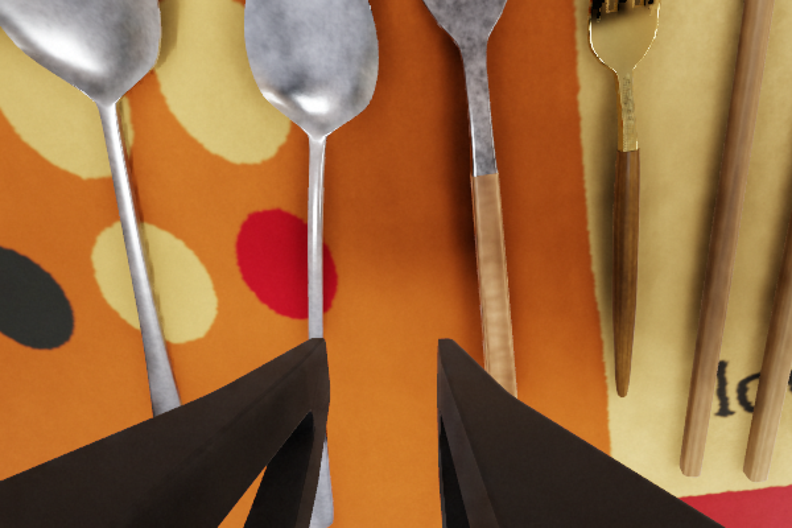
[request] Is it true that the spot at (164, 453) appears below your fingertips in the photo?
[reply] Yes
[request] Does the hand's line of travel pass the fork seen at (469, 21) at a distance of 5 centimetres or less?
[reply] No
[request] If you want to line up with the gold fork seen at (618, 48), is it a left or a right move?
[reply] right
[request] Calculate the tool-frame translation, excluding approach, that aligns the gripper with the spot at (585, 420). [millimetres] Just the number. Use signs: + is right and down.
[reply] +68, +68
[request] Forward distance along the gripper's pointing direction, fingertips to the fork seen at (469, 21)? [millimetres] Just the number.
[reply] 53
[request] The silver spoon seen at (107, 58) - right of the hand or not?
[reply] No
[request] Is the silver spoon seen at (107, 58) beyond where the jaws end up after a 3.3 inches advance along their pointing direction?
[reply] No
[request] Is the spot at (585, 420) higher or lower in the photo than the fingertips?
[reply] Lower
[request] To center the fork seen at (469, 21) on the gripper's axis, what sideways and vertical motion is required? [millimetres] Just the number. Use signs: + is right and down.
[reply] +19, -63
